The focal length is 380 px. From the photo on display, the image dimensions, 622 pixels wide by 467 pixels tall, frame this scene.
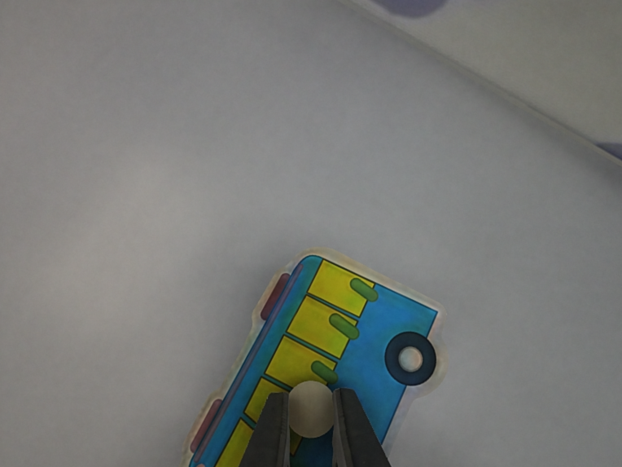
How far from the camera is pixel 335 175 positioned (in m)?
0.193

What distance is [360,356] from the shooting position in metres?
0.107

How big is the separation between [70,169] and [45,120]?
1.27 inches

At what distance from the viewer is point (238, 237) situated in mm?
185

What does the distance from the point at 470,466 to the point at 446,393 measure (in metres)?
0.030

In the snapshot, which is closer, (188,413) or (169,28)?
(188,413)

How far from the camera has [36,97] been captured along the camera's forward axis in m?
0.203

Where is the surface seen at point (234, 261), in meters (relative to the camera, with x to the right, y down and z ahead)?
(-0.036, 0.013, 0.183)

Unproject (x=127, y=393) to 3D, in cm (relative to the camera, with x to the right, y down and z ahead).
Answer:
(-8.1, 7.0, 16.9)

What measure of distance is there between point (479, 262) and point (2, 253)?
0.227 meters

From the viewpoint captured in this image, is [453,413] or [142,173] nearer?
[453,413]

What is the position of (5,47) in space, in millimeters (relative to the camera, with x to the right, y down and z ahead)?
(-167, -102, 210)

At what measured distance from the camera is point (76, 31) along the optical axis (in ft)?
0.699

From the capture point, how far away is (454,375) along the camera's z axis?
0.170 meters

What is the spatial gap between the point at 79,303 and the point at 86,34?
0.483 feet

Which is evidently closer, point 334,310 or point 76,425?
point 334,310

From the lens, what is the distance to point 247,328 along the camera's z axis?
0.575 ft

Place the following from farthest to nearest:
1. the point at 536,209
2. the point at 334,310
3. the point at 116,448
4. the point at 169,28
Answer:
the point at 169,28
the point at 536,209
the point at 116,448
the point at 334,310

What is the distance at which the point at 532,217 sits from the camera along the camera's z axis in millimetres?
187

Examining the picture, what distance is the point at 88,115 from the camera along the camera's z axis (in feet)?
0.659

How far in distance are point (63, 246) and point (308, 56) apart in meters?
0.158

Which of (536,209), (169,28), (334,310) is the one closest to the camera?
(334,310)

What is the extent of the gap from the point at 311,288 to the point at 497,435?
0.118m
